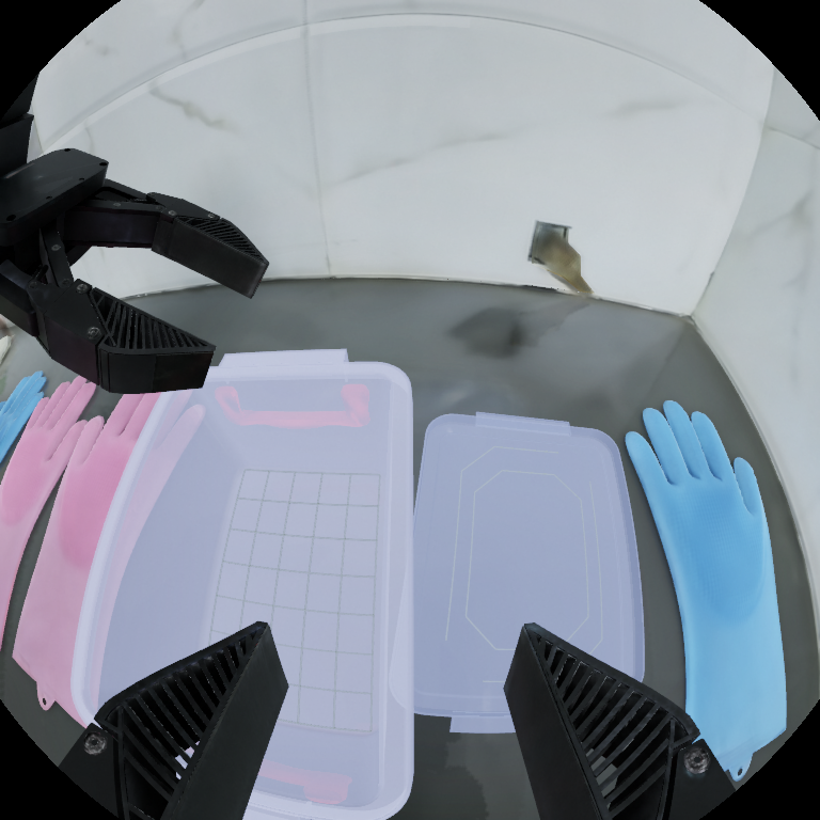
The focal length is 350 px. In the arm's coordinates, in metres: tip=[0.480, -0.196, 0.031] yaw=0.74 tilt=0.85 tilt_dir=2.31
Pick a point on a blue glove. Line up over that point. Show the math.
Blue glove: pixel (742, 597)
Going straight down, the gripper lands at: (396, 651)
Offset right in the image ≈ 0.245 m
Offset up in the image ≈ -0.014 m, ignoring height (the point only appears above the landing spot because of the viewpoint)
Image right, in the arm's axes = (cos(yaw), sin(yaw)) = (cos(0.74), sin(0.74)) = (0.738, 0.674)
Image up, in the arm's axes = (-sin(yaw), cos(yaw)) = (-0.674, 0.738)
Move = offset right * image right + offset up * image up = 0.245 * (0.738, 0.674) + (-0.014) * (-0.674, 0.738) = (0.190, 0.155) m
Target = tip + move = (0.480, -0.196) + (0.190, 0.155) = (0.670, -0.041) m
Distance to move = sqrt(0.190^2 + 0.155^2) = 0.245 m
Lined up to begin with (within 0.02 m)? 0.245 >= 0.02, so no
